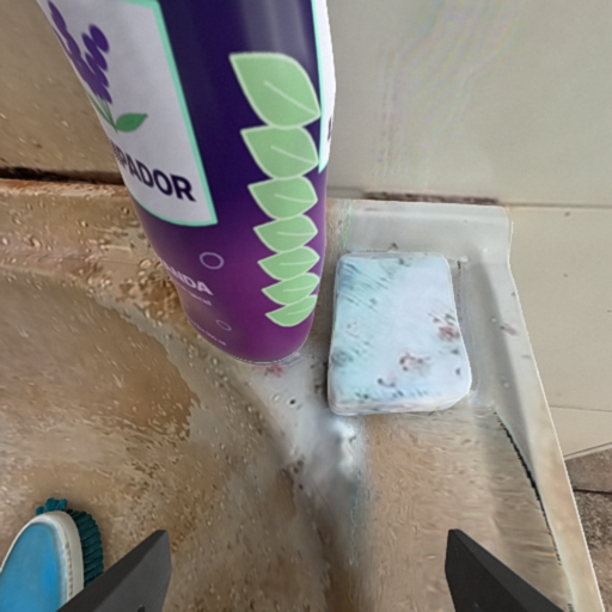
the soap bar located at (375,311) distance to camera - 155mm
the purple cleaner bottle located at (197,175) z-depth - 77mm
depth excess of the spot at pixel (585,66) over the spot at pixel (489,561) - 54mm
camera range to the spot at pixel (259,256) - 102mm
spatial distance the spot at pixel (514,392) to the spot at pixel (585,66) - 127mm
